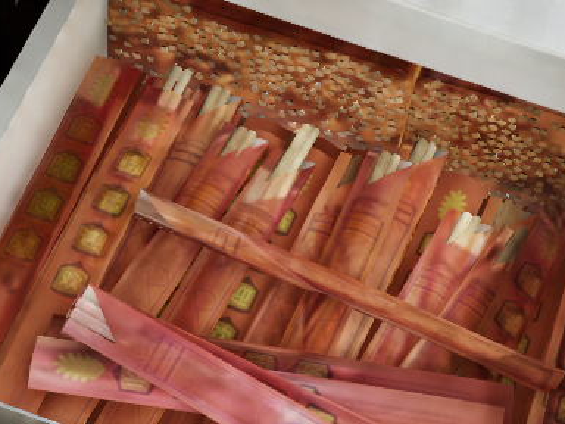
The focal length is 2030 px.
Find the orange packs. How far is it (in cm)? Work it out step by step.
Location: (242, 243)
Edges: (135, 201), (558, 384)
Apparent span = √((558 - 135)² + (384 - 201)²) = 461 px
Physical span ≈ 22.2 cm
Depth = focal length · physical span / apparent span = 2030 · 22.2 / 461 = 97.8 cm
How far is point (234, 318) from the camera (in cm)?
99.8
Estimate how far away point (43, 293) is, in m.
0.97
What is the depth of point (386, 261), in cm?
101.2
